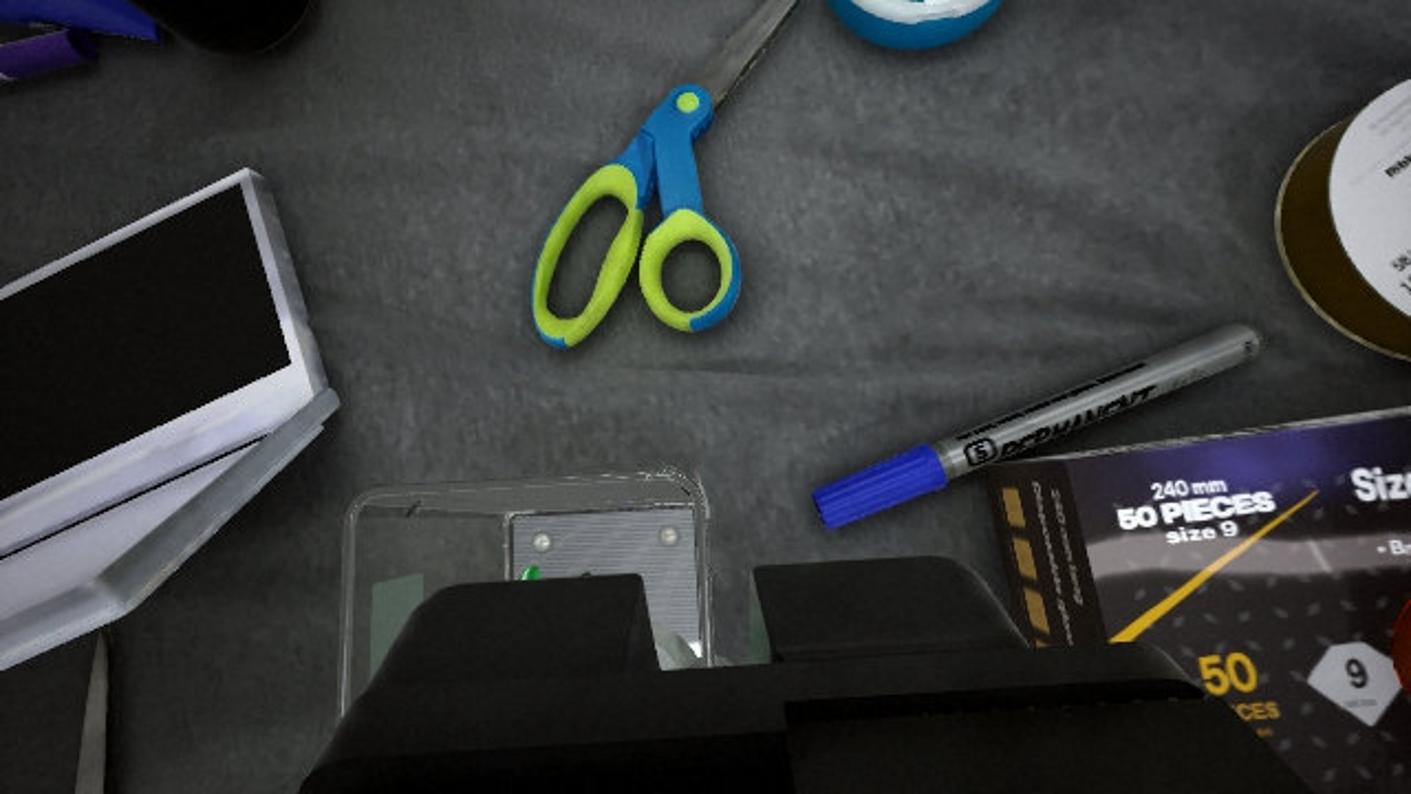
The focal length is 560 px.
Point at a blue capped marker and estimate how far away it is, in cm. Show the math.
Pixel: (1154, 378)
Opposite edges: (941, 461), (1260, 333)
Size in pixels = √((1260 − 941)² + (461 − 333)²) = 344 px
True size ≈ 11.7 cm
Distance = focal length × true size ÷ size in pixels = 560 × 11.7 ÷ 344 = 19.0 cm
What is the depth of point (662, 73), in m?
0.251
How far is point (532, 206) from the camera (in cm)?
25.3
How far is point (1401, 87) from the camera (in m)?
0.193
